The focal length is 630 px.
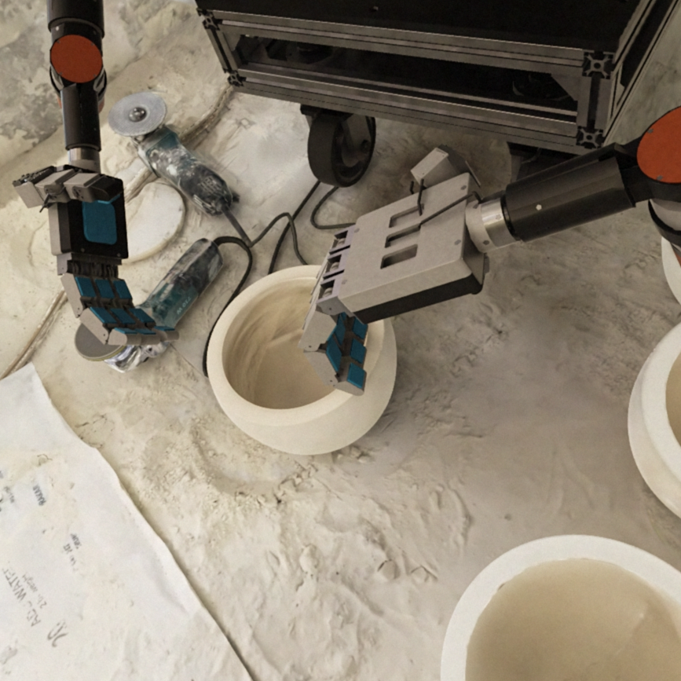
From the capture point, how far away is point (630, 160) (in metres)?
0.432

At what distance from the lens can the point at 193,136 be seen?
1231mm

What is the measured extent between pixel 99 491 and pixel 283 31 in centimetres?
64.7

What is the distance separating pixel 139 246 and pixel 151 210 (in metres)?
0.085

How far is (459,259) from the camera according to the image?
46.4 centimetres

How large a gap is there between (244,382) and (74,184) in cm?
31.1

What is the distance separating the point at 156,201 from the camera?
1.157m

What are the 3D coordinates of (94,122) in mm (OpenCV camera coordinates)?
(-330, -292, 842)

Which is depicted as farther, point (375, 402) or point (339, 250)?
point (375, 402)

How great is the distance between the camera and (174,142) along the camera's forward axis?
1.147 meters

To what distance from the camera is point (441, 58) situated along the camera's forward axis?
0.675 meters

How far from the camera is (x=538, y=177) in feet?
1.494

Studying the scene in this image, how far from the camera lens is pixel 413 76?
807 mm

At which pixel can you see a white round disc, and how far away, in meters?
(166, 208), 1.143 meters

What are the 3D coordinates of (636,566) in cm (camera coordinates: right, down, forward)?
(23.5, 18.0, 50.4)

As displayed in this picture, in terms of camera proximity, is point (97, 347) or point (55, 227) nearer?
point (55, 227)

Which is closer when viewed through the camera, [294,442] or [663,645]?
[663,645]

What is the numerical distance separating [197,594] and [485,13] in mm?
713
